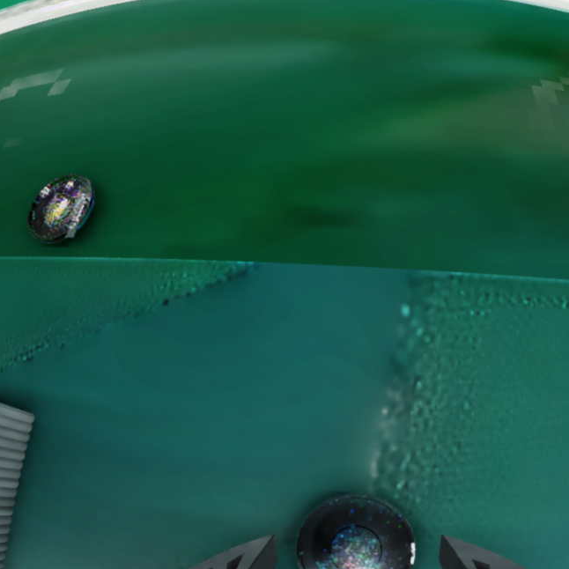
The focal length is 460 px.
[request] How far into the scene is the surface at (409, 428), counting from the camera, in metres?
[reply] 0.166 meters
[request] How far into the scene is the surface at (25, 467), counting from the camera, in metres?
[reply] 0.178 meters
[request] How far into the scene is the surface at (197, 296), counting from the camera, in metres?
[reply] 0.203 meters
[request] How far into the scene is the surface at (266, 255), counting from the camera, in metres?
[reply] 0.207 meters
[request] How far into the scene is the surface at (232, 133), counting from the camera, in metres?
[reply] 0.244 meters
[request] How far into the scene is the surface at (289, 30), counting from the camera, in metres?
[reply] 0.284 meters
